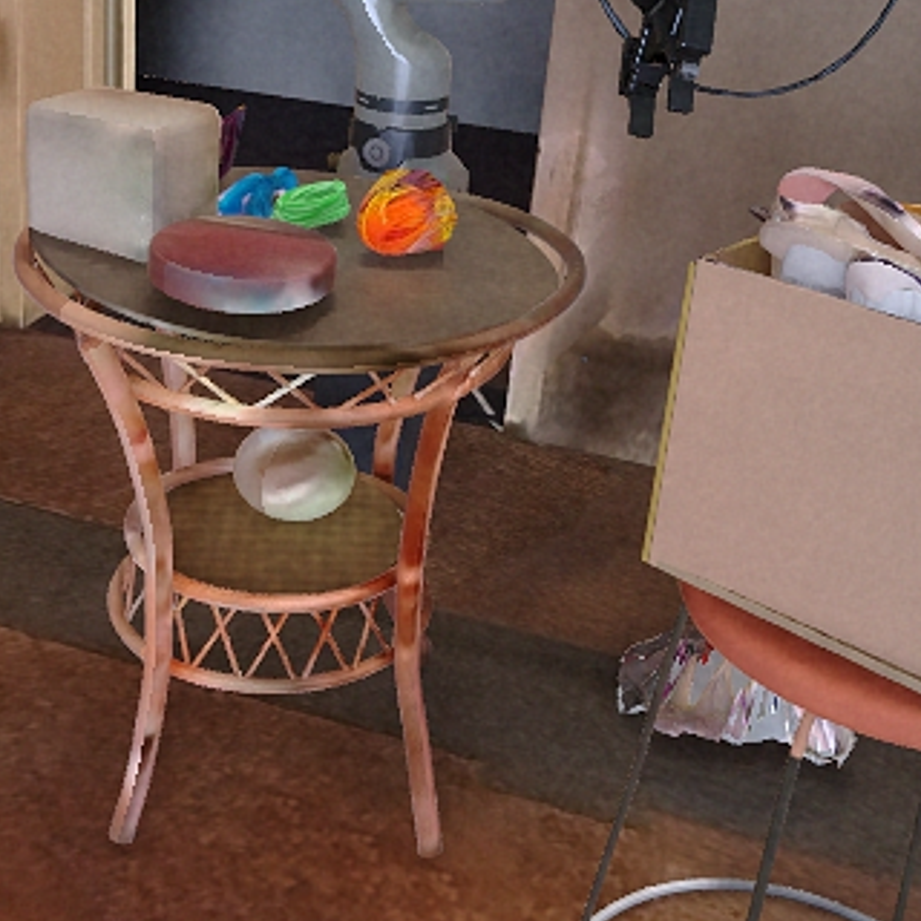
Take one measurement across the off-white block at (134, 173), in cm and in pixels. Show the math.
Physical size ≈ 15.5 cm
Edge pixels: (26, 170), (218, 177)
Size in pixels = sqrt((218 - 26)^2 + (177 - 170)^2) = 192 px
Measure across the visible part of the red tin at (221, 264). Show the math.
Physical size ≈ 14.0 cm
Edge pixels: (146, 264), (336, 264)
Size in pixels = 336 - 146 = 190 px
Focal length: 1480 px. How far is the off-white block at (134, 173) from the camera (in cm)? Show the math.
Distance = focal length * physical size / size in pixels = 1480 * 15.5 / 192 = 119.5 cm
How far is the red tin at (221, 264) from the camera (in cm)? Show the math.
Distance = focal length * physical size / size in pixels = 1480 * 14.0 / 190 = 109.1 cm
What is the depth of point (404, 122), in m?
1.707
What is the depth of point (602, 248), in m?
2.033
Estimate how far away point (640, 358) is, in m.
2.067
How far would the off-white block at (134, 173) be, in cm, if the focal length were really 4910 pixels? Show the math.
Distance = focal length * physical size / size in pixels = 4910 * 15.5 / 192 = 396.4 cm
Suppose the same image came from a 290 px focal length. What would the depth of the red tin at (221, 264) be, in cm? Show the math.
Distance = focal length * physical size / size in pixels = 290 * 14.0 / 190 = 21.4 cm
